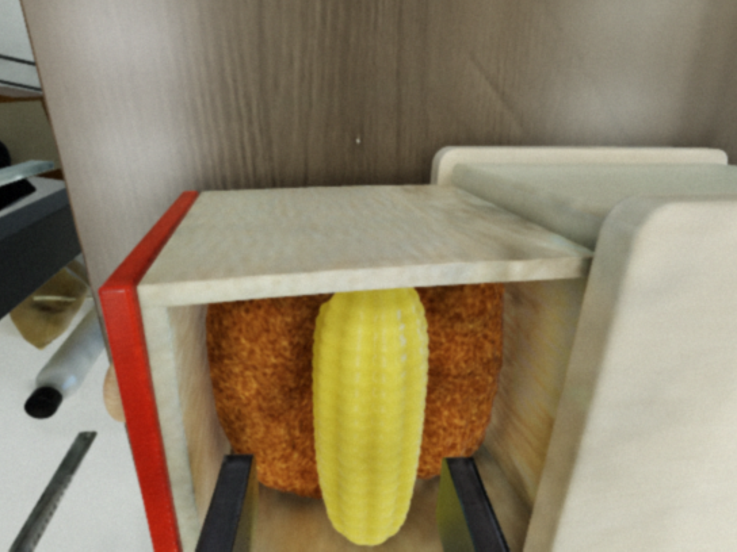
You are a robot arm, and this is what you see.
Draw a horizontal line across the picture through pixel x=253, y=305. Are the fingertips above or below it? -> below
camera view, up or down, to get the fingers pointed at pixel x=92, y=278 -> up
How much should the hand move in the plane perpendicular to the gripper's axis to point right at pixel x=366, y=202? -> 0.9 centimetres to the right, 5.3 centimetres up
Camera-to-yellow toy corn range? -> approximately 11.0 centimetres
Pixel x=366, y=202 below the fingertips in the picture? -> no
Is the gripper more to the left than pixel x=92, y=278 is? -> no
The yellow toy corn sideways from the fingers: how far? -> 0.5 centimetres to the right
